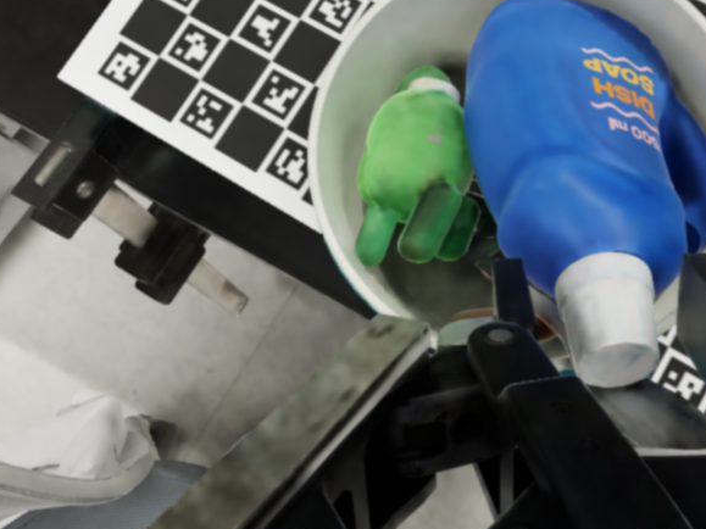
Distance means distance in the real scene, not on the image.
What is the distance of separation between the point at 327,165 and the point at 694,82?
11.6cm

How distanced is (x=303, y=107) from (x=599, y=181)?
14.1cm

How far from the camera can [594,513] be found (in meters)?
0.07

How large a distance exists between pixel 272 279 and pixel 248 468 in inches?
41.48

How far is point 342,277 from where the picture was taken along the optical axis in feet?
1.02

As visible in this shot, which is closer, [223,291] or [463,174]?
[463,174]

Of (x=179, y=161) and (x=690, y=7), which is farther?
(x=179, y=161)

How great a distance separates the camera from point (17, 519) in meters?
0.58

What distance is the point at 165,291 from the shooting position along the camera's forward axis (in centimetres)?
40.2

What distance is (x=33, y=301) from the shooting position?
1.19 metres

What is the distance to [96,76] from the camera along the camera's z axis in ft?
0.97

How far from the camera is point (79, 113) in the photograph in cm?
29.6

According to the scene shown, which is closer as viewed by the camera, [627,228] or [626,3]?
[627,228]

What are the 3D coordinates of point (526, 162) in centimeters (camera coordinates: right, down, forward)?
(4.4, -2.6, 17.6)

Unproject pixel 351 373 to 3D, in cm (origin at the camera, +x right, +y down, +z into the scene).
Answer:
(0.0, 1.6, 11.0)

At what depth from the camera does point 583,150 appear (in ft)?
0.56

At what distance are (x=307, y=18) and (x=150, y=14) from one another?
0.06 m
